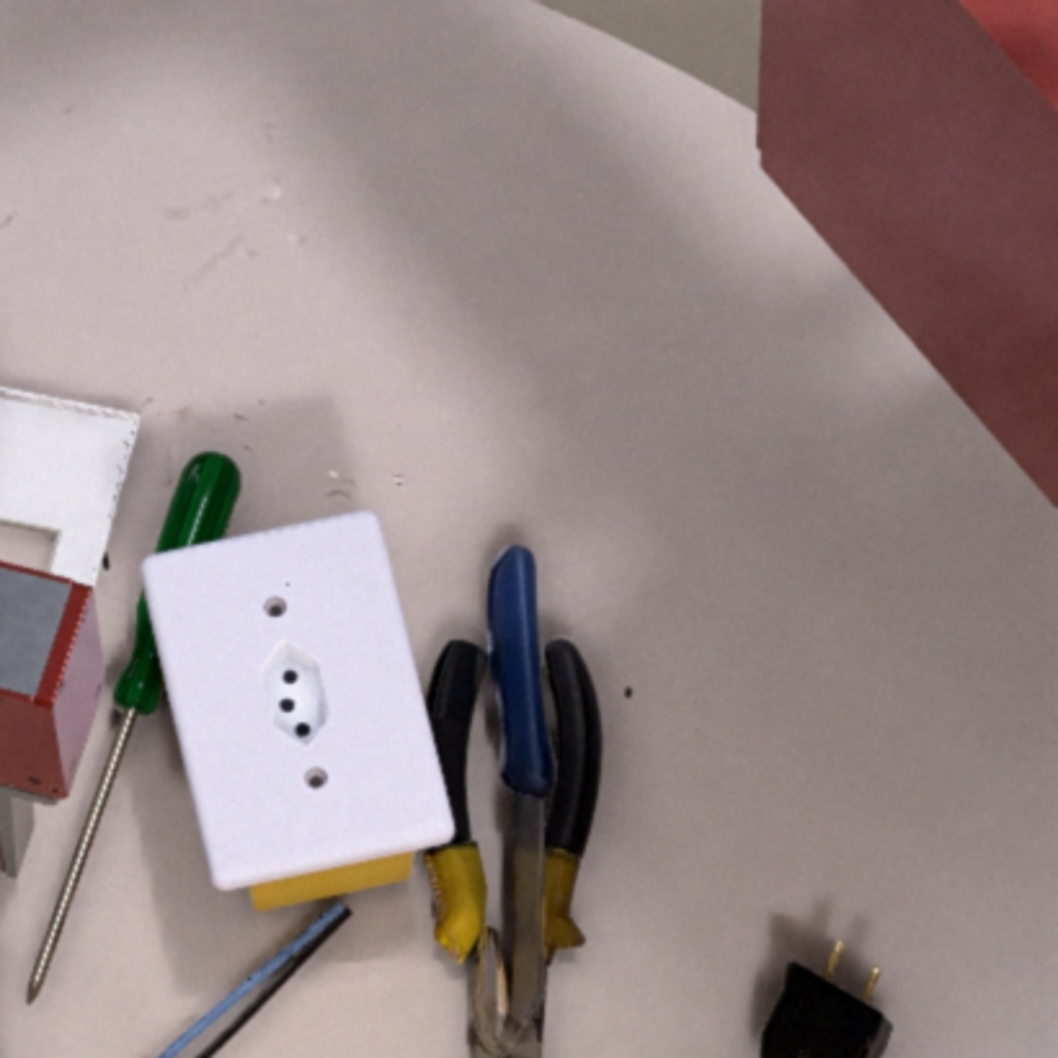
> how long is the thing, the white wall socket @ [334, 739]
A) 0.4ft
B) 0.7ft
C) 0.2ft
A
> 0.1ft: is the white wall socket @ [334, 739] wider than that?
A) Yes
B) No
A
> Estimate depth: the white wall socket @ [334, 739].
A) 12.6ft
B) 8.1ft
B
